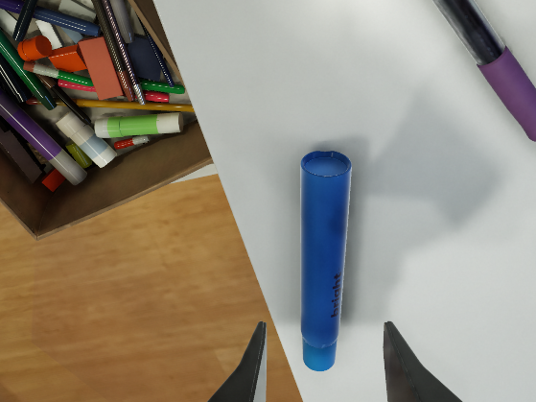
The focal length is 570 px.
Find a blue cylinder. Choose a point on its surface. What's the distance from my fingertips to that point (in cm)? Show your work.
Where the fingertips would meet: pixel (324, 336), depth ≈ 20.4 cm
Blue cylinder: pixel (319, 246), depth ≈ 23.4 cm
Ahead = object depth − fingertip depth = 23.4 − 20.4 = 3.0 cm
Right of the fingertips ≈ 0.0 cm
Down from the fingertips ≈ -2.9 cm
Total distance = √(ahead² + right² + down²) = √(3.0² + 0.0² + (-2.9)²) = 4.2 cm
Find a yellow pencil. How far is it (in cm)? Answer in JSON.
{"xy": [181, 106], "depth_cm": 51.0}
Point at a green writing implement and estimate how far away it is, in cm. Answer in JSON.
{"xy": [35, 67], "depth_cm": 47.4}
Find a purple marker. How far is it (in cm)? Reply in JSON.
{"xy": [17, 115], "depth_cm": 49.3}
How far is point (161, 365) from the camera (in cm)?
145.4
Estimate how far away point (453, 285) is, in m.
0.271
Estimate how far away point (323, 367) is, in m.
0.280
